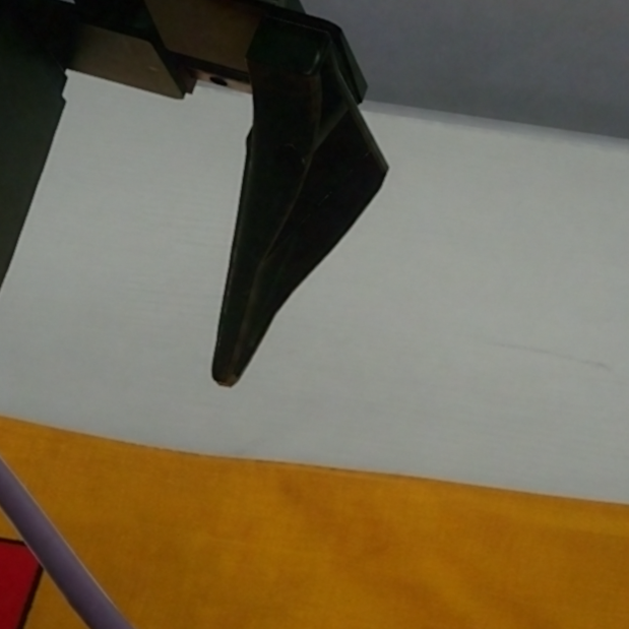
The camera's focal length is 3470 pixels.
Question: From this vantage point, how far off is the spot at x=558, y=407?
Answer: 1.27 meters

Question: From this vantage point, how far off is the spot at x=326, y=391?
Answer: 1.27 meters

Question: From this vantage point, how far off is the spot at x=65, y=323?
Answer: 1.29 meters

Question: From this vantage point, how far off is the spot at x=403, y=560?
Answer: 1.20 meters

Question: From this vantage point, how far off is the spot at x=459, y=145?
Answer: 1.40 meters

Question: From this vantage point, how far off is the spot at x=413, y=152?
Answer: 1.39 meters

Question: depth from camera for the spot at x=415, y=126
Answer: 1.40 meters

